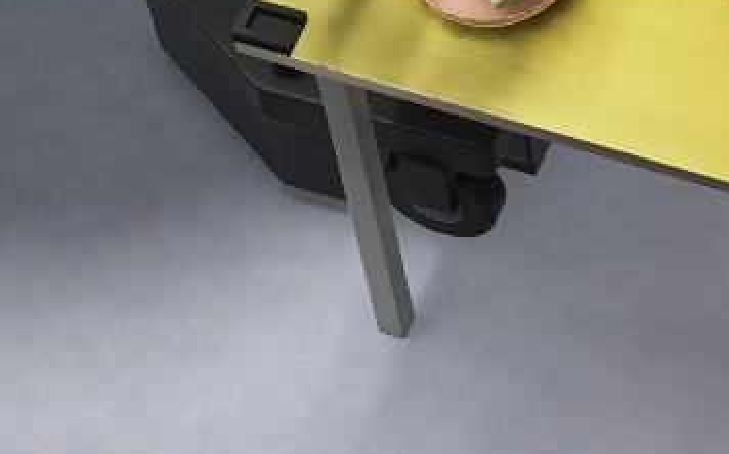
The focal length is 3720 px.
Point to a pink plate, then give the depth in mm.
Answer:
(469, 7), 4429 mm

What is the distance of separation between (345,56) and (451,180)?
1.963 feet

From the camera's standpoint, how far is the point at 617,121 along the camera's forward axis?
14.185 feet

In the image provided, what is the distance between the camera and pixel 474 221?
5.067m

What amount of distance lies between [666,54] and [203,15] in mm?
891

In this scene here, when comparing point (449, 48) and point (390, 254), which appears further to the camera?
point (390, 254)

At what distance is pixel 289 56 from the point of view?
4.426m

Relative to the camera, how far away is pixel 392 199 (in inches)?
200.98

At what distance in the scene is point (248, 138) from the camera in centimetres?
520.1

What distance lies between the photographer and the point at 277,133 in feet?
16.629

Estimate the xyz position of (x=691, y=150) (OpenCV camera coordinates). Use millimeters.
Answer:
(377, -89, 4291)

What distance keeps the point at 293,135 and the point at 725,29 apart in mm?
865

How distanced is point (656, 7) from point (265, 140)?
0.881 metres

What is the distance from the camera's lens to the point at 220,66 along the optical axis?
5.074 meters

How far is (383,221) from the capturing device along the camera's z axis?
4.844 m

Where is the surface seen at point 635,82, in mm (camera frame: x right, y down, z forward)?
(317, -169, 4349)

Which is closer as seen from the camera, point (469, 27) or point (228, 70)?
point (469, 27)
